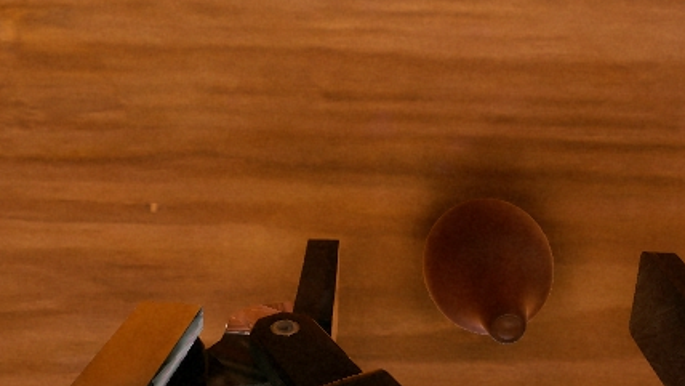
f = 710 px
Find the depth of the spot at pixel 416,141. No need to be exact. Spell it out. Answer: Seven inches.
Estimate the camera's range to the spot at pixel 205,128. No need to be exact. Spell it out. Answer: Seven inches.
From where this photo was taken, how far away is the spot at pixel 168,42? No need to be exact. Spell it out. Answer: Seven inches.
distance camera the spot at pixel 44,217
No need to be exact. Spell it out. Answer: Seven inches.
